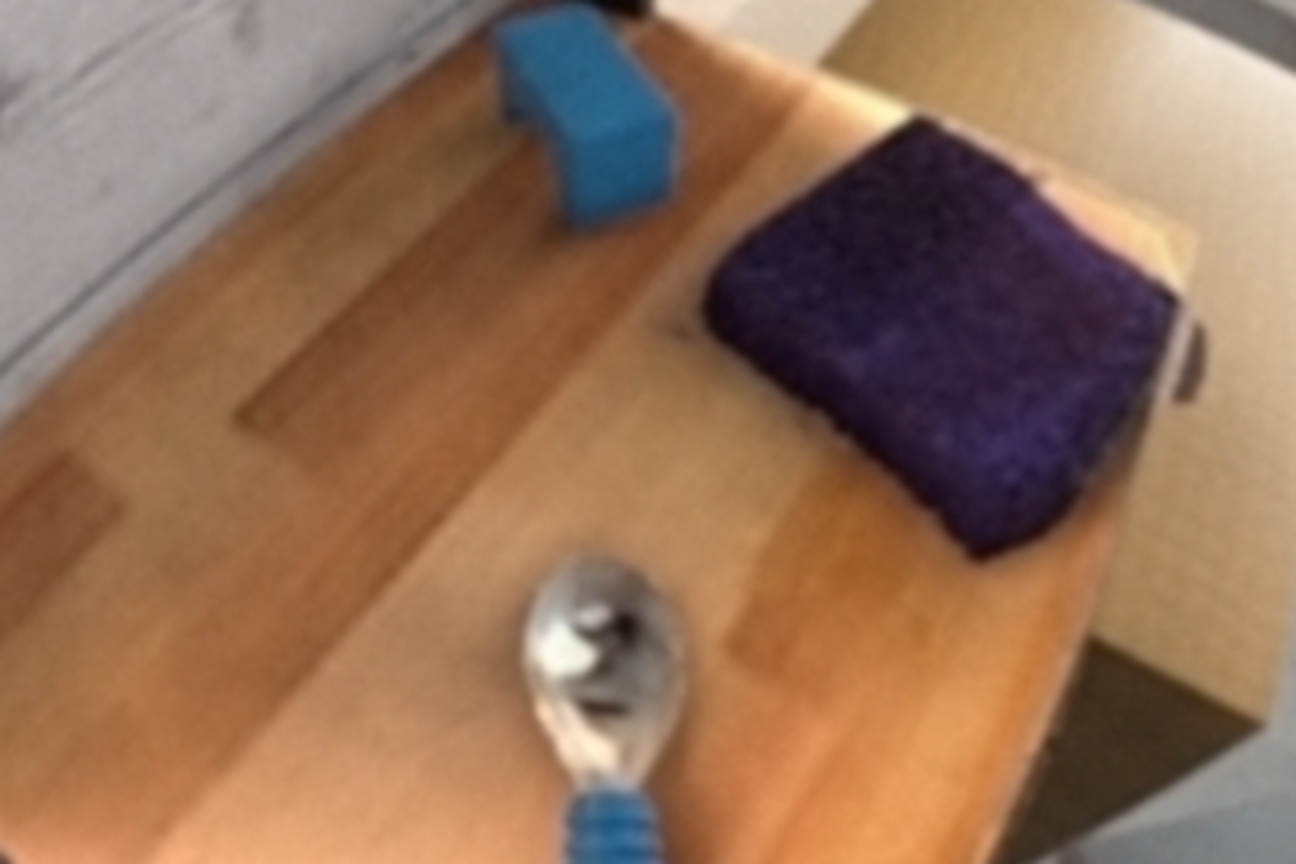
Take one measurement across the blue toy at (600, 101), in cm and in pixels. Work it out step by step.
Actual span: about 3.3 cm
Endpoints: (543, 137), (646, 73)
Apparent span = sqrt((646 - 543)^2 + (137 - 73)^2) = 121 px
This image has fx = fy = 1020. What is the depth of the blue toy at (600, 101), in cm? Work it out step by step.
Depth = focal length * actual span / apparent span = 1020 * 3.3 / 121 = 27.8 cm
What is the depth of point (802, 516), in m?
0.216
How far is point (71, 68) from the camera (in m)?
0.210
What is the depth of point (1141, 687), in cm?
42.4
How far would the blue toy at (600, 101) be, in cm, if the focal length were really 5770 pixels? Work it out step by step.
Depth = focal length * actual span / apparent span = 5770 * 3.3 / 121 = 157.4 cm
